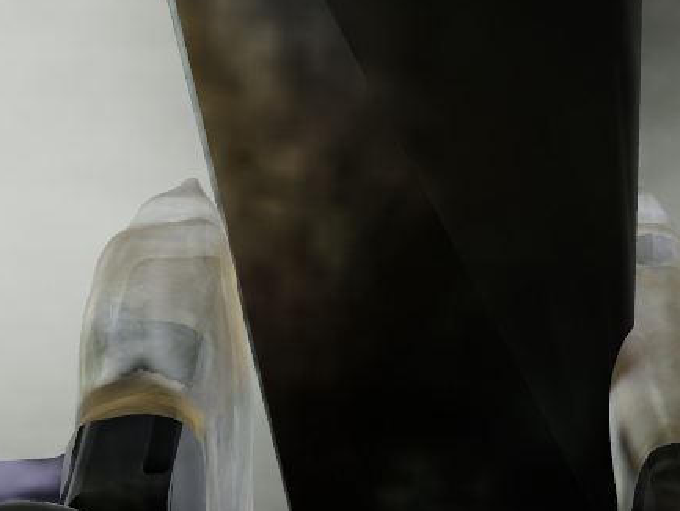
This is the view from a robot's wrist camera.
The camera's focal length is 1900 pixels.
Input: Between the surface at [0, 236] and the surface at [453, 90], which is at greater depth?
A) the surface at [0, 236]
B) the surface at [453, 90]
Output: A
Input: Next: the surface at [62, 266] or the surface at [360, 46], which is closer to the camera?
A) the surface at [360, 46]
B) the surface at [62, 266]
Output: A
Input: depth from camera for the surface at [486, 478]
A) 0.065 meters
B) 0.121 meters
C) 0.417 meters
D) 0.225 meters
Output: B
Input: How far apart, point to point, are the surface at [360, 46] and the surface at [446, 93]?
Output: 0.008 meters
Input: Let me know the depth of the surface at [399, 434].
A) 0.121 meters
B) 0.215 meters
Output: A
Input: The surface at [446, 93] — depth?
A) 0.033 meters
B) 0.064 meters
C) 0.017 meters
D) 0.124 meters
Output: D
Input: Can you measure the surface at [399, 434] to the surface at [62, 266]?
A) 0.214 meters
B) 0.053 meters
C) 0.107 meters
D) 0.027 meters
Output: A
